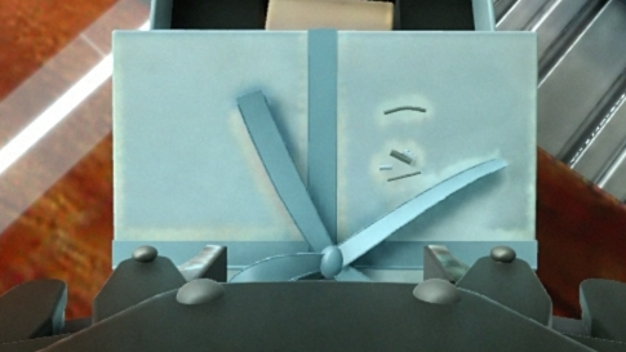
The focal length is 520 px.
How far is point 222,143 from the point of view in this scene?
183 mm

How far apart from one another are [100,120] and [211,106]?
0.430ft

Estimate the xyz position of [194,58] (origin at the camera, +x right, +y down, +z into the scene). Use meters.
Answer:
(-0.041, -0.041, 0.180)

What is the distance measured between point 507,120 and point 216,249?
0.353 feet

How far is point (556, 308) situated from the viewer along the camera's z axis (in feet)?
0.838

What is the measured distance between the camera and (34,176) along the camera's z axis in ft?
0.916

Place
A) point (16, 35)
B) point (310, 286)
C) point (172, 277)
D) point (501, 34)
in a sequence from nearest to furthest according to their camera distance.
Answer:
point (310, 286) → point (172, 277) → point (501, 34) → point (16, 35)

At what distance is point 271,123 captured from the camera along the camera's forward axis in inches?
7.01

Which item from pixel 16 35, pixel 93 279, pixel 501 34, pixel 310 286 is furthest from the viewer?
pixel 16 35

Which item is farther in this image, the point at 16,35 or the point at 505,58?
the point at 16,35

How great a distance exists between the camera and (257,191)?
18.4cm

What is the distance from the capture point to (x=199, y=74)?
0.181 metres

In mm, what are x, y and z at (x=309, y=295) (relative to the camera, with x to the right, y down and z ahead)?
(0, 16, 70)

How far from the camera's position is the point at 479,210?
0.600ft

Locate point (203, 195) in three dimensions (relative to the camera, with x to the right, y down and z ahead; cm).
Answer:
(-3.8, 0.7, 18.5)

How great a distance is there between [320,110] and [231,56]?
0.119 feet

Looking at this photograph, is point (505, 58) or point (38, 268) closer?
point (505, 58)

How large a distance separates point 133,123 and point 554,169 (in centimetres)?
21.0

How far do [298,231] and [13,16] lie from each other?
0.233m

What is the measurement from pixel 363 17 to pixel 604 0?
0.181 metres

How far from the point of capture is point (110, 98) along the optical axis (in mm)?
288

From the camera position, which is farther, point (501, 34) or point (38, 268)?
point (38, 268)

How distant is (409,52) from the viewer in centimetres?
17.8
